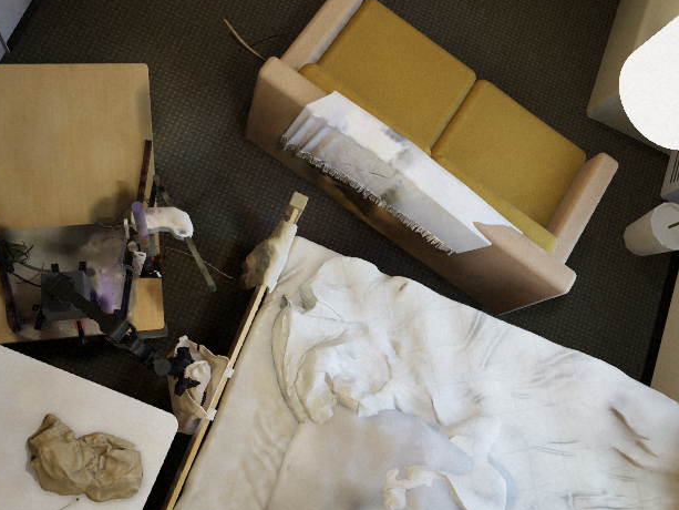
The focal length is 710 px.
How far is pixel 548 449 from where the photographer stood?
3.050m

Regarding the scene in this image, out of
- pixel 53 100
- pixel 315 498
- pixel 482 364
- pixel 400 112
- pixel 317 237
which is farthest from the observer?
pixel 317 237

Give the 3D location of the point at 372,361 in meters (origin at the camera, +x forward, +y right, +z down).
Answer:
(2.963, 0.138, 0.443)

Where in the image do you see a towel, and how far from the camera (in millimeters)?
(267, 253), 2699 millimeters

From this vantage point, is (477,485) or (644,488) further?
(644,488)

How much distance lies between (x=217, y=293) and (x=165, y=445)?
121.2cm

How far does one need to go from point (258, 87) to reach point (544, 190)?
1509 millimetres

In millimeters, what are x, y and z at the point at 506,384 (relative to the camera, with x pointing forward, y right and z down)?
(3071, 720, 555)

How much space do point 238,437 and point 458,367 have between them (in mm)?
950

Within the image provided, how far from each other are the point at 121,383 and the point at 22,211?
1.025 metres

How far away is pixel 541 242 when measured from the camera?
3206mm

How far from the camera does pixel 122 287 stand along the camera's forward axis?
2.735 metres

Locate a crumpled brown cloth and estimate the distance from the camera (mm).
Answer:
[111,471], 2366 mm

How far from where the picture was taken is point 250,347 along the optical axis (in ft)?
9.529

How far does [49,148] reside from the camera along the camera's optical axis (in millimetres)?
2796

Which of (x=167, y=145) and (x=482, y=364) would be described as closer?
(x=482, y=364)

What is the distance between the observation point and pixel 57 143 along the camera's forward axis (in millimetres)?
2806

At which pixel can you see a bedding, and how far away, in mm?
(345, 455), 2706 mm

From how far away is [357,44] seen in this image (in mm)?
3534

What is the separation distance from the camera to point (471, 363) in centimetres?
302.4
